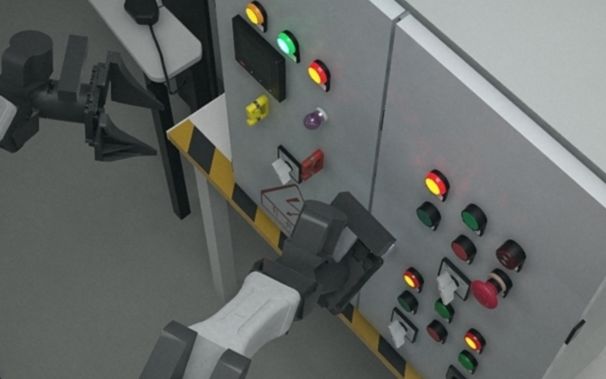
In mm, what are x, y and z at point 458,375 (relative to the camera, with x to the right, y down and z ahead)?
(229, 274, 1574)

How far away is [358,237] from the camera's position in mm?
1331

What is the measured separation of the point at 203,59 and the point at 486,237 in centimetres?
117.5

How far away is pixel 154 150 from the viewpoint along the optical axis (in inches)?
59.30

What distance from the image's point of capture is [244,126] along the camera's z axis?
1.679 metres

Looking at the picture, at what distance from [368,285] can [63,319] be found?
1158 millimetres

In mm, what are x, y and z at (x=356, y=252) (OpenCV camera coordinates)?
(69, 81, 1375)

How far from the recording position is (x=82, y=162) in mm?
2794

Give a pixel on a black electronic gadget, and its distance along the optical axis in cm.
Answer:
[138, 5], 222.9 cm

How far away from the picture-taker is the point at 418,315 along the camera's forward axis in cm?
157.2

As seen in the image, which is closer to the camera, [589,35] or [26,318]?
[589,35]

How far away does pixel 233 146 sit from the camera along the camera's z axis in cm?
178.5

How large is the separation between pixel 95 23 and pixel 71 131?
1.192 feet

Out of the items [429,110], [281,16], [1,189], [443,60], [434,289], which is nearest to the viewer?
[443,60]

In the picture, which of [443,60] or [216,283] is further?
[216,283]

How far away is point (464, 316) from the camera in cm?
143.2

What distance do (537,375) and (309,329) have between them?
1255 mm

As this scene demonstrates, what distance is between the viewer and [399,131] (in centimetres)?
124.5
